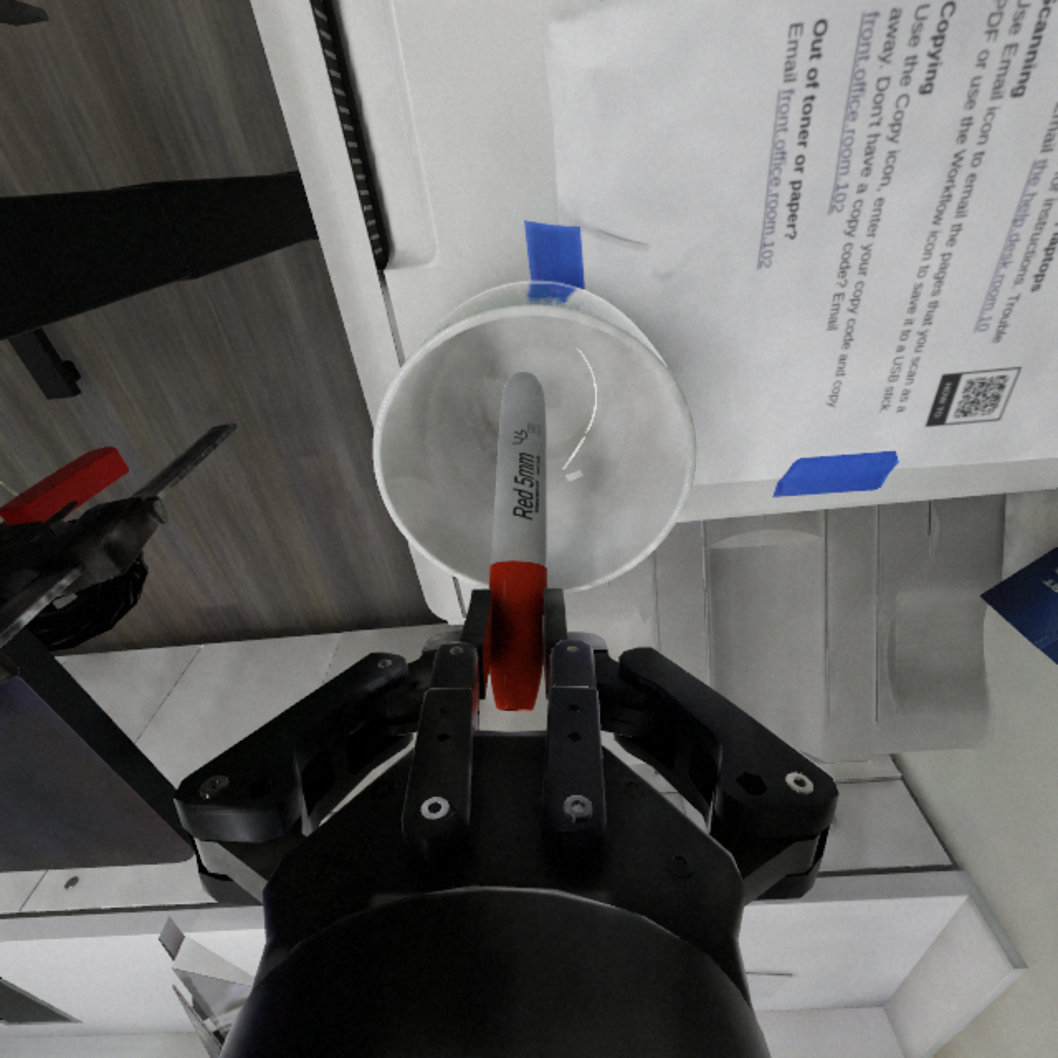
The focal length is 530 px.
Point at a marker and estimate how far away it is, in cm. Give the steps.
Location: (521, 519)
Edge pixels: (495, 469), (547, 469)
Size in pixels = 547 - 495 = 52 px
True size ≈ 2.1 cm
Distance = focal length × true size / size in pixels = 530 × 2.1 / 52 = 21.4 cm
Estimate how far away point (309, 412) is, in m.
1.324
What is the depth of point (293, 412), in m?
1.324
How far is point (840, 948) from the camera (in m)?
1.042
